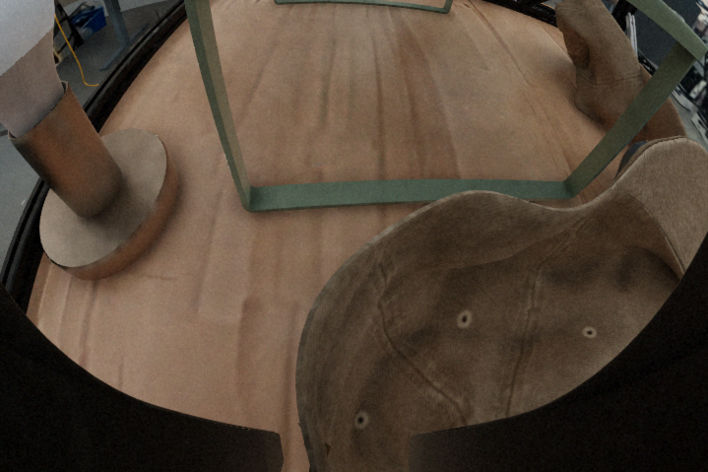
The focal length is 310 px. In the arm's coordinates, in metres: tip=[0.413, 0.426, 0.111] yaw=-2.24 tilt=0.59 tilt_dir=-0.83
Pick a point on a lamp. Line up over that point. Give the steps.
Lamp: pixel (115, 215)
Where the gripper would land: (339, 433)
Gap right in the image ≈ -0.122 m
Gap up in the image ≈ 0.091 m
Image right, in the arm's axes = (cos(yaw), sin(yaw)) = (cos(-2.24), sin(-2.24)) = (-0.620, -0.784)
Image up, in the arm's axes = (-sin(yaw), cos(yaw)) = (0.784, -0.620)
Move = gap right × image right + gap up × image up = -0.122 × (-0.620, -0.784) + 0.091 × (0.784, -0.620) = (0.147, 0.039) m
New position = tip + move = (0.413, 0.426) + (0.147, 0.039) = (0.560, 0.465) m
Distance to move = √(0.147² + 0.039²) = 0.152 m
Lined up to begin with (within 0.02 m)? 0.152 ≥ 0.02, so no
